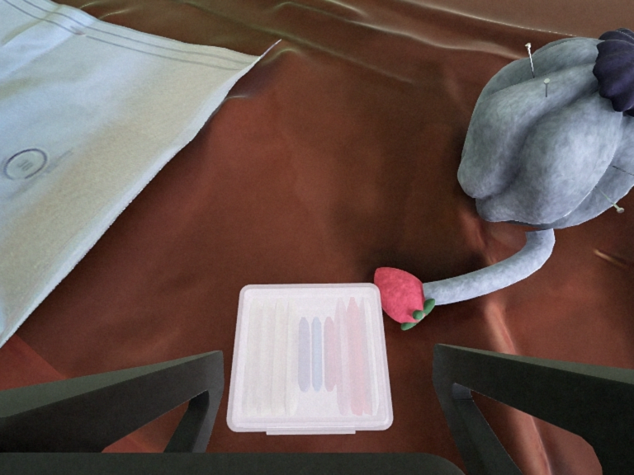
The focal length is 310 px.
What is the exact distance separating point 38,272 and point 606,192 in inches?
10.05

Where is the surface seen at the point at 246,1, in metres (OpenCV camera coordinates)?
(-0.063, -0.213, 0.282)

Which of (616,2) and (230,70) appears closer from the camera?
(230,70)

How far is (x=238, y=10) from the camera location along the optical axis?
27.7 cm

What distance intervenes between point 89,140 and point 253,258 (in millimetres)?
140

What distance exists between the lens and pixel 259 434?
0.130 metres

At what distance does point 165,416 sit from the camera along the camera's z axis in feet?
0.427

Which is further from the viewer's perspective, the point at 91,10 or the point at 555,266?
the point at 91,10

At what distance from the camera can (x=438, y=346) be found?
0.336 ft

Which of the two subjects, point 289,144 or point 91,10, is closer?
point 289,144

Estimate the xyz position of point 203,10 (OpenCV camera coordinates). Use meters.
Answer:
(-0.100, -0.200, 0.276)

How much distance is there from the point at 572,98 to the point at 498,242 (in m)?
0.074

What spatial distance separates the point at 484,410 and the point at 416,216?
0.096m

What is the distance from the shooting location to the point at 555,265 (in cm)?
16.2

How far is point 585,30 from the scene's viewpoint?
25.8 centimetres

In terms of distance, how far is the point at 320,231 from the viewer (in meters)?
0.174

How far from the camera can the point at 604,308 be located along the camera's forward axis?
0.152 metres
